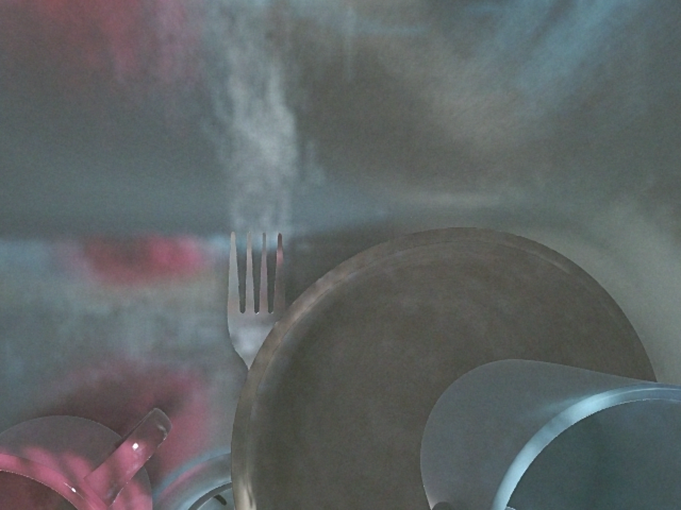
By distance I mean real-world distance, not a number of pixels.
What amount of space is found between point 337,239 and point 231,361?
0.080 metres

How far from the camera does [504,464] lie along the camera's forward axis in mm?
115

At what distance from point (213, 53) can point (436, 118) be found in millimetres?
56

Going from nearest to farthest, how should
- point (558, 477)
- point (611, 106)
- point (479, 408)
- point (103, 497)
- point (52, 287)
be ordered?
1. point (611, 106)
2. point (479, 408)
3. point (103, 497)
4. point (558, 477)
5. point (52, 287)

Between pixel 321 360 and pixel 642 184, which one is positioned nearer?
pixel 642 184

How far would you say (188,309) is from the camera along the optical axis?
0.789ft

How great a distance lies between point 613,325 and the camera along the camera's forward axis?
0.696 ft

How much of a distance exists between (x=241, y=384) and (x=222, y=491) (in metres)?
0.058

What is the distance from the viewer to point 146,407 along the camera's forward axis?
23.8cm

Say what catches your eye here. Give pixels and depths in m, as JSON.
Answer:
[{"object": "utensil", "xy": [246, 332], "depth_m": 0.241}]

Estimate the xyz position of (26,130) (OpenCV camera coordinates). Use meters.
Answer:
(-0.079, -0.031, 0.125)

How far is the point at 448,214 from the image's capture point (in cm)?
21.6

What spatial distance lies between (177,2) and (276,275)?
0.163m

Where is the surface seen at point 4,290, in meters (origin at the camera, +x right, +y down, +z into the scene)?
(-0.154, 0.016, 0.228)

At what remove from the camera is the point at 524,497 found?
0.632ft

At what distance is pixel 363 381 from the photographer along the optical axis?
243 mm

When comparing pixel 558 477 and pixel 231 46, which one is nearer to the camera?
pixel 231 46

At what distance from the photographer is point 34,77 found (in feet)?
0.330
